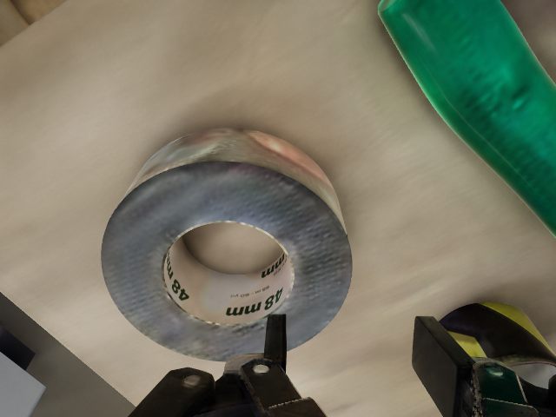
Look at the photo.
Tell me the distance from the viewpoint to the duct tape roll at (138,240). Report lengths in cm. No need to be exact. 22
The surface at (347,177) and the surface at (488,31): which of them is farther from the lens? surface at (347,177)
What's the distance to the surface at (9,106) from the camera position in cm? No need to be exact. 23
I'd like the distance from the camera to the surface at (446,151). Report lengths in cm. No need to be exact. 25
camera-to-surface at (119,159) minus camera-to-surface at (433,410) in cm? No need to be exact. -13
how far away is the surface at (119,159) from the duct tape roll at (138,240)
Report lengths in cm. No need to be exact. 6
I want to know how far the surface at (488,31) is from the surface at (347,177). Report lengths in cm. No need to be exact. 11
